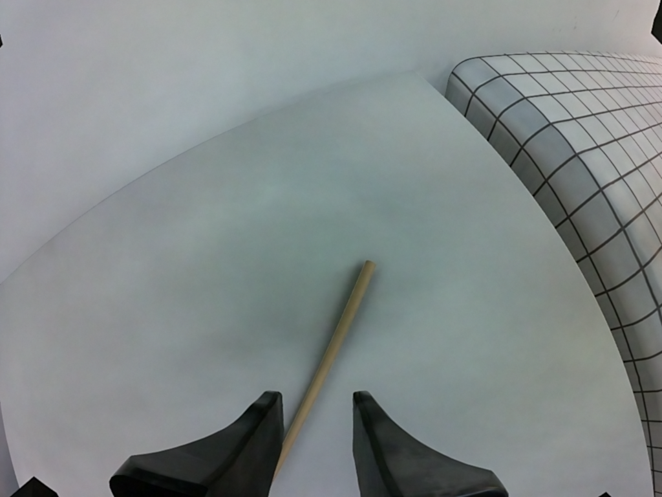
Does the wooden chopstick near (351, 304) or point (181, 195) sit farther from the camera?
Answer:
point (181, 195)
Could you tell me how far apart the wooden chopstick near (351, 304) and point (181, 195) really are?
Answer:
about 16.2 centimeters
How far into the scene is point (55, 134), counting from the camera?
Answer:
about 14.8 centimeters
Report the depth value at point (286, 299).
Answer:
about 17.2 centimeters
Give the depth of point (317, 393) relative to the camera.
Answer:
about 14.5 centimeters
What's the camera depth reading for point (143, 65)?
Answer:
about 15.0 centimeters
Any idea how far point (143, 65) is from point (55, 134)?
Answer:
about 9.7 centimeters
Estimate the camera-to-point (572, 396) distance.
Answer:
about 12.4 centimeters
